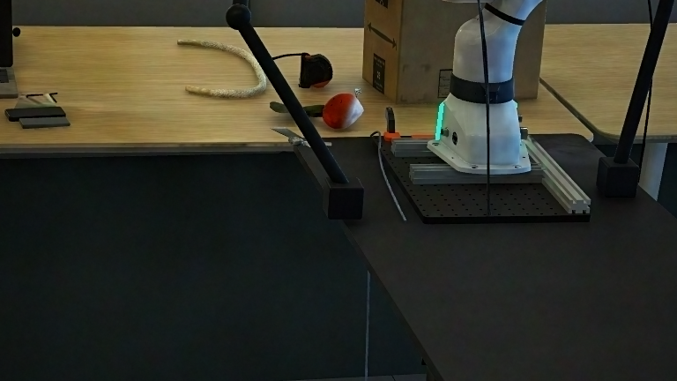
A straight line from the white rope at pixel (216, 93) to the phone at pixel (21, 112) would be 43 cm long.
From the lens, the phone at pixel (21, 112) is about 357 cm away.
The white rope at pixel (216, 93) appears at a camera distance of 378 cm.
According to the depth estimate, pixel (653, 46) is 315 cm from the camera.
